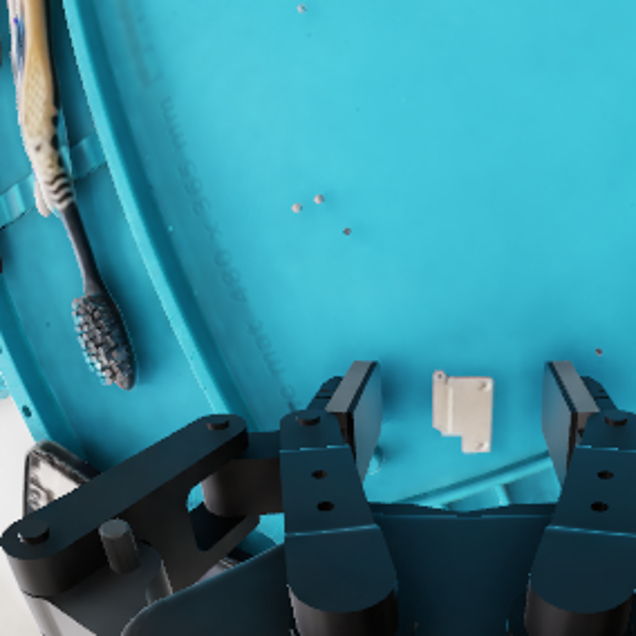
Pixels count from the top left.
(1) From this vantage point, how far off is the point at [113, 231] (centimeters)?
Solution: 16.9 cm
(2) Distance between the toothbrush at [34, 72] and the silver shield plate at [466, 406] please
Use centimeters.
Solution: 16.6 cm
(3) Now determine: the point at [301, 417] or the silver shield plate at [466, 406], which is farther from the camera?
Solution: the silver shield plate at [466, 406]
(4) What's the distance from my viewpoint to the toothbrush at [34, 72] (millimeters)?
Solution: 149 mm
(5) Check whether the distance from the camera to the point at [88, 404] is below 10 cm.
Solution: no
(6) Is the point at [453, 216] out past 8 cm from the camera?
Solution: yes
